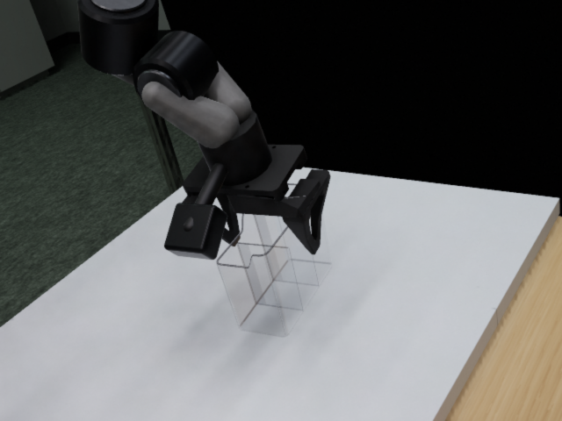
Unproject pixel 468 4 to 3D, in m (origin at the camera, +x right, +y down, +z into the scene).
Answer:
(0.431, -0.474, 1.594)

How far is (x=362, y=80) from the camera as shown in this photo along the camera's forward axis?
1.88 metres

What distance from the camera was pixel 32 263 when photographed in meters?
2.23

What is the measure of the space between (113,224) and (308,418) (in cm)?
186.6

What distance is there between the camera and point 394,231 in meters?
0.79

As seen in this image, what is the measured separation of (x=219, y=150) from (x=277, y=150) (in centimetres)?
6.7

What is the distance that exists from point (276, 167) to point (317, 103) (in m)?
1.45

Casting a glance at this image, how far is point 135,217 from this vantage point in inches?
92.64

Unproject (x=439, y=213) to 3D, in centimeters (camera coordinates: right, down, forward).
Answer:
(18.3, 0.4, 80.0)

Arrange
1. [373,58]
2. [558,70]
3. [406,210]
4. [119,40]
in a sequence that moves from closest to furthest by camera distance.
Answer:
1. [119,40]
2. [406,210]
3. [558,70]
4. [373,58]

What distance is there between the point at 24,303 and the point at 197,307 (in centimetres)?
146.6

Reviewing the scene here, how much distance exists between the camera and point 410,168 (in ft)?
6.52

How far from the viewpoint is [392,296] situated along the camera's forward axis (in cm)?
68.9

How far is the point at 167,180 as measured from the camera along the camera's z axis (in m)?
2.20

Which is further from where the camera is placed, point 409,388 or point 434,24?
point 434,24

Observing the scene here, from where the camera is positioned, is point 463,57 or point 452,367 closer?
point 452,367

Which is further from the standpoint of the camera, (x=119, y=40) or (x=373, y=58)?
(x=373, y=58)

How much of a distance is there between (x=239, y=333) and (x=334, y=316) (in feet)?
0.32

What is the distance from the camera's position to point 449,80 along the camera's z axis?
5.744 ft

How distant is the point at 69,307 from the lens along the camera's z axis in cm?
79.5

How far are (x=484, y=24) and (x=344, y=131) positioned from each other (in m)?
0.56

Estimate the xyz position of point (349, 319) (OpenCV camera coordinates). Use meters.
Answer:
(0.067, 0.106, 0.673)

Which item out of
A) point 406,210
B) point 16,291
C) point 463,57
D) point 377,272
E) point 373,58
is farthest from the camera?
point 16,291
